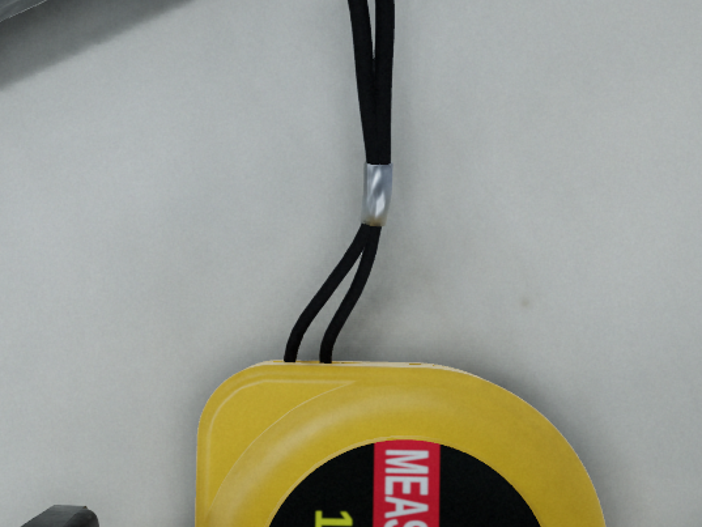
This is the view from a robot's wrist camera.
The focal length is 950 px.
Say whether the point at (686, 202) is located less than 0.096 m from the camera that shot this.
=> no
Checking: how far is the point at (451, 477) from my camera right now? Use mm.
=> about 127 mm
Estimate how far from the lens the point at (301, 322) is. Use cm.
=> about 13.5 cm
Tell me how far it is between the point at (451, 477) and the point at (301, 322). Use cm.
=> about 3.0 cm
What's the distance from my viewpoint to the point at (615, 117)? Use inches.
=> about 6.0 in
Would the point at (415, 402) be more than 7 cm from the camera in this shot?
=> yes
